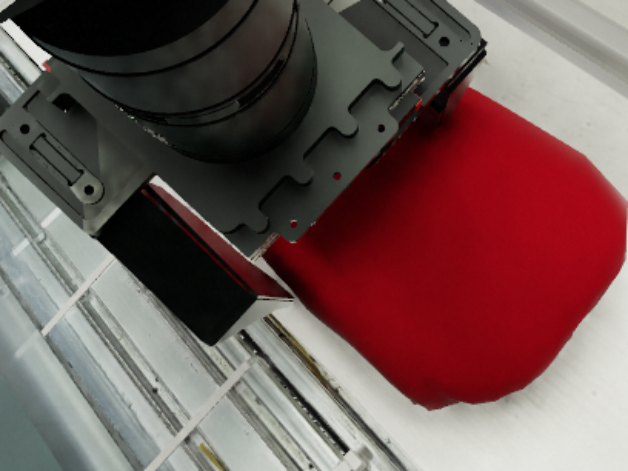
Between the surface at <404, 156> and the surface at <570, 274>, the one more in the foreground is the surface at <570, 274>.
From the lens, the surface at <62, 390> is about 43.5 cm away.
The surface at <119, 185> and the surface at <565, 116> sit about 20.4 cm from each other.
